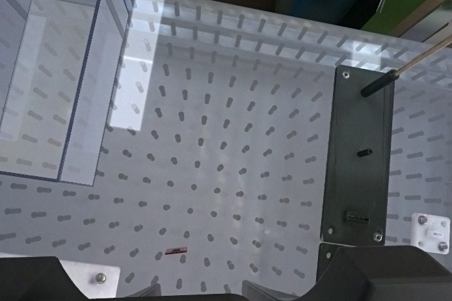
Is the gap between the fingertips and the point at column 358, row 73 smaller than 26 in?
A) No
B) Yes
B

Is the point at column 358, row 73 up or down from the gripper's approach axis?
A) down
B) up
B

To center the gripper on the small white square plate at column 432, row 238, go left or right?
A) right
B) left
A

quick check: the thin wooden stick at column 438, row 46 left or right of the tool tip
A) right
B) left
A

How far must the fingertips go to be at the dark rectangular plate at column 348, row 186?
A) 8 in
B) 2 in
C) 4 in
A

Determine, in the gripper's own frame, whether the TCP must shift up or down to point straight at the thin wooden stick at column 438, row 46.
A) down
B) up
B

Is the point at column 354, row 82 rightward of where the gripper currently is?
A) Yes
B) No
A

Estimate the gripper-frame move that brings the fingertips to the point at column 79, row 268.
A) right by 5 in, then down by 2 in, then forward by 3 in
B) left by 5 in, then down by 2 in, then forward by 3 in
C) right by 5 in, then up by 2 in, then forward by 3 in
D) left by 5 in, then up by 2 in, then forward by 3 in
B

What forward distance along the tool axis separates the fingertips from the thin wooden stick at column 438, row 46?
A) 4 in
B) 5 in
A

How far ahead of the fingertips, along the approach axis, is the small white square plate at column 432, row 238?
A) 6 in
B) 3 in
B

